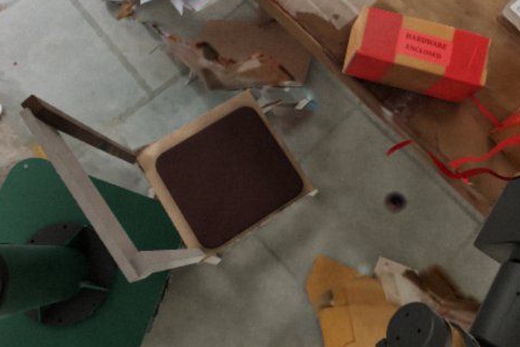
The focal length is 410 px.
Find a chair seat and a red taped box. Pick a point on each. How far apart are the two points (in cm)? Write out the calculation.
Chair seat: at (215, 166), depth ~ 88.4 cm
Red taped box: at (453, 60), depth ~ 57.0 cm
Offset across the image ~ 38.6 cm
Depth offset = 88.4 - 57.0 = 31.4 cm
Straight-line distance = sqrt(offset across the image**2 + depth offset**2) = sqrt(38.6**2 + 31.4**2) = 49.8 cm
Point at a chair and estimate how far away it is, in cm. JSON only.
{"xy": [123, 251], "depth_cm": 47.2}
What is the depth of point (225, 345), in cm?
124.6
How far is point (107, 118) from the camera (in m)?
1.403
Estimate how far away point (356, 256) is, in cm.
132.2
